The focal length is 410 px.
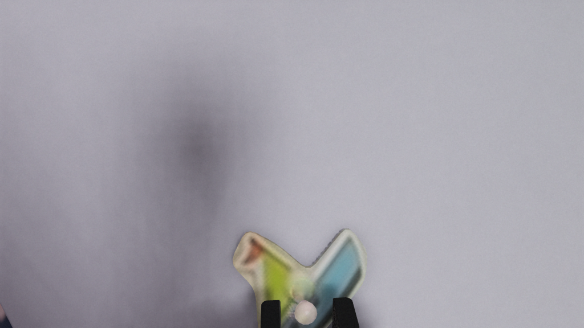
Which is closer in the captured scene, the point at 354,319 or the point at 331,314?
the point at 354,319

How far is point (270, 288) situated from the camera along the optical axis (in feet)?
0.617

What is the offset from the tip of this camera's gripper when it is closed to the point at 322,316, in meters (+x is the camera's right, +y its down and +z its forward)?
(0.008, 0.005, 0.016)

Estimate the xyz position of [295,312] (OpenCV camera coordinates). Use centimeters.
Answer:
(0.2, 6.4, 17.8)

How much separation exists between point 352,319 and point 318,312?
3.2 centimetres

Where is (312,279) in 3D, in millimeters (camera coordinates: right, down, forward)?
(9, 53, 189)

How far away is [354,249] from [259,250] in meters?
0.044

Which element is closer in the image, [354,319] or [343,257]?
[354,319]

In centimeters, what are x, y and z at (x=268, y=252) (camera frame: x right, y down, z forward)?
(-1.1, 4.0, 18.8)

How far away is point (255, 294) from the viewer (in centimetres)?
18.8

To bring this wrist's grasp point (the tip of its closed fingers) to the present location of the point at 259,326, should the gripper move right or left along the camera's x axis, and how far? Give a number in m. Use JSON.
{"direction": "left", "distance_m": 0.021}

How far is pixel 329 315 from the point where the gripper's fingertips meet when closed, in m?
0.020

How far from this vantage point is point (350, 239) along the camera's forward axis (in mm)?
189

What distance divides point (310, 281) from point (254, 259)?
0.028 metres

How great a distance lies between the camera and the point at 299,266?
0.618 ft

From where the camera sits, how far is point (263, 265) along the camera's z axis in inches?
7.39

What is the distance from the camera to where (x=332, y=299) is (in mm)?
189

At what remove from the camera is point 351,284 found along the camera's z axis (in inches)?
7.45

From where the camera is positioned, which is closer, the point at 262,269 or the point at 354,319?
the point at 354,319

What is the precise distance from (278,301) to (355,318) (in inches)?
1.28

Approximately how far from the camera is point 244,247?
18.7 cm

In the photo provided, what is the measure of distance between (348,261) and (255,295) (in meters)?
0.045

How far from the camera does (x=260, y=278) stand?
0.616 feet
